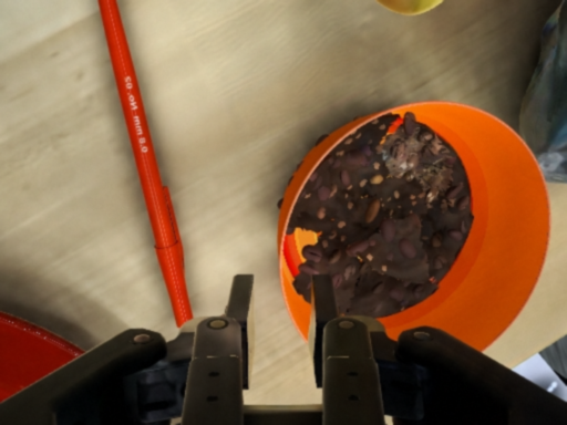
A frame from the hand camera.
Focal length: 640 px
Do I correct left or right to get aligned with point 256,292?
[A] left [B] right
A
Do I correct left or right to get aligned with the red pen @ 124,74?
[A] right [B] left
B
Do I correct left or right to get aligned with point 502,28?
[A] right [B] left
A
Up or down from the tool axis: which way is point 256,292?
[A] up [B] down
B
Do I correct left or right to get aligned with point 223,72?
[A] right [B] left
B
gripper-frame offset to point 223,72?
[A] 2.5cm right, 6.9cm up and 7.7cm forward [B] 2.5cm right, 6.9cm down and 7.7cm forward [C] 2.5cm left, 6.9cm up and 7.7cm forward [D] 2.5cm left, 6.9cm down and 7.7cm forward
C
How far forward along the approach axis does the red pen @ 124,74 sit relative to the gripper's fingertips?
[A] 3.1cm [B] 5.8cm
B
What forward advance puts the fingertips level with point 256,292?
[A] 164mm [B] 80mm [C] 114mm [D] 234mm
B
